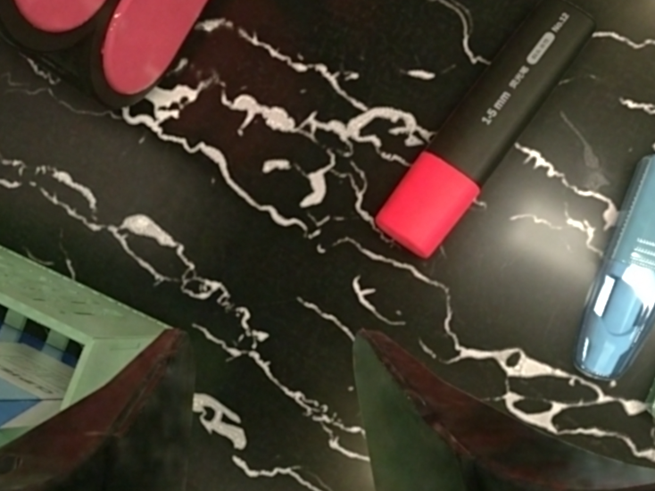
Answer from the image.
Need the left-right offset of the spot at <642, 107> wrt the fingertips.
14.7 centimetres to the right.

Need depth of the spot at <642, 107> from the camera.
26.0 centimetres.

